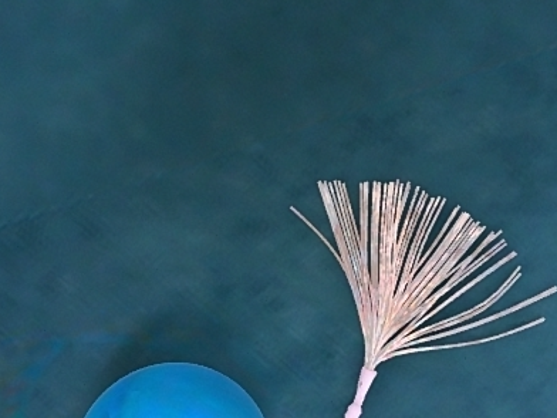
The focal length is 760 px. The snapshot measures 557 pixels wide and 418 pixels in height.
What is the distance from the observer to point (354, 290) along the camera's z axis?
0.271 m

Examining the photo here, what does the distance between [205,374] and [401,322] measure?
74 millimetres

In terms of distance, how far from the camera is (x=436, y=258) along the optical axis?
0.269 meters

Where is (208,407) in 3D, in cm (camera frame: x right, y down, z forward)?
(-2.1, 5.9, 22.6)

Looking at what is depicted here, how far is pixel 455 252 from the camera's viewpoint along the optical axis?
0.269 metres

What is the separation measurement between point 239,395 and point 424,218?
90 millimetres

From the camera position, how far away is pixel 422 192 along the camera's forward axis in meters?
0.271

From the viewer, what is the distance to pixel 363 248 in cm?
27.0

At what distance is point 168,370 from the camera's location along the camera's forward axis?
9.37 inches

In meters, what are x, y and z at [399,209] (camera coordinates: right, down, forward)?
(0.043, 0.000, 0.271)

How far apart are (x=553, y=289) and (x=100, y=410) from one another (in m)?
0.160

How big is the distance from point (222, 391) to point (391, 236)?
8.2 centimetres

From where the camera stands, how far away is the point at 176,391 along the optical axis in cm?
22.8

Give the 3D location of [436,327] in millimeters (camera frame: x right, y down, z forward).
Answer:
(56, 42, 268)

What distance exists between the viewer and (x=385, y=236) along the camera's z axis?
270 millimetres

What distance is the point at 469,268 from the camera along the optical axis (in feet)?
0.881
